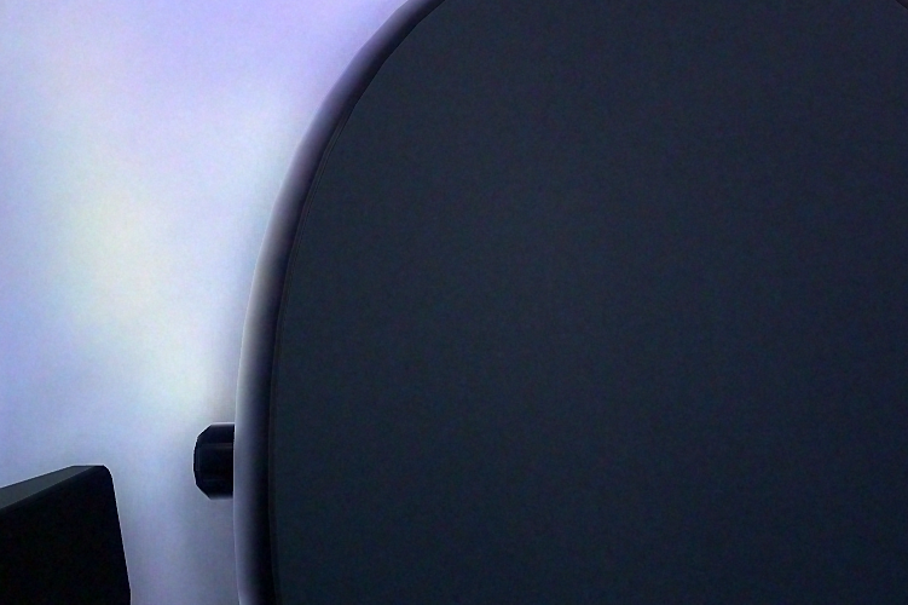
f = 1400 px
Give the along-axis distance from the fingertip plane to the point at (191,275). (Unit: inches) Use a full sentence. Moving straight along its axis, the tool tip reaches the level of the point at (191,275) after 0.9 in.
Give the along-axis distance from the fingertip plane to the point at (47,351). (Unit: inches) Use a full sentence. Moving straight along its axis, the tool tip reaches the level of the point at (47,351) after 0.8 in.
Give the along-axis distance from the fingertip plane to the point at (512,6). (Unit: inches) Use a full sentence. Moving straight along its axis, the tool tip reaches the level of the point at (512,6) after 0.5 in.
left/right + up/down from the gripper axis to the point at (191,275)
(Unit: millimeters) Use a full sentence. The alignment correction needed for the point at (191,275) in the gripper's own frame is 44 mm to the left and 13 mm up.
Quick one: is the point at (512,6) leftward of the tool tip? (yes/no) Yes
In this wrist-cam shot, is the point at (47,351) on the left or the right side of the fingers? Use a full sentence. To grasp the point at (47,351), the jaws have to slide left.
